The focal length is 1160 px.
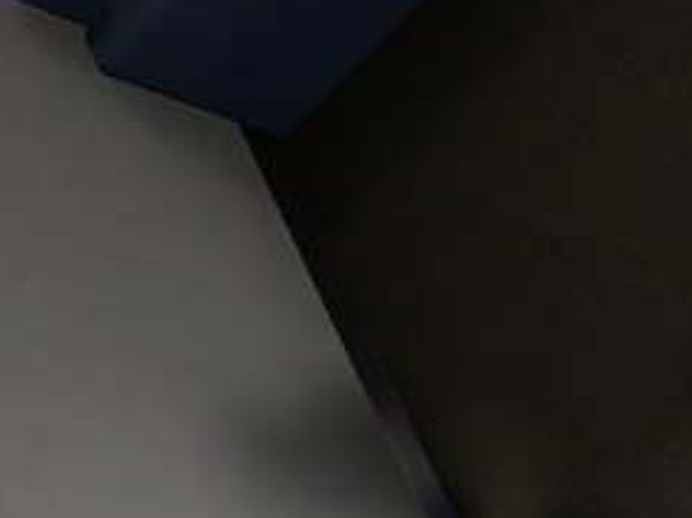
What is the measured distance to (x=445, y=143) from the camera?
302.5 centimetres

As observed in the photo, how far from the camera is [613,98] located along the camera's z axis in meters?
2.702

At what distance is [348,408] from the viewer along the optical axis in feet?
9.231

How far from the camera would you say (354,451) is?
271.5 cm

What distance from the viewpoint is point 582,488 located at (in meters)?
2.582

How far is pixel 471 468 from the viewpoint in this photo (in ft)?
9.182

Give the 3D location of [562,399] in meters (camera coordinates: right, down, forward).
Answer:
(0.499, 0.328, 2.657)

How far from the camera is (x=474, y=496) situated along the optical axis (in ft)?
9.117

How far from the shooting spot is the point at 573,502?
101.99 inches

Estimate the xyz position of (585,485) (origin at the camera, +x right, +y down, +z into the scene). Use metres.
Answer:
(0.537, 0.515, 2.578)

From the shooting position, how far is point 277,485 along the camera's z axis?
246.4 cm
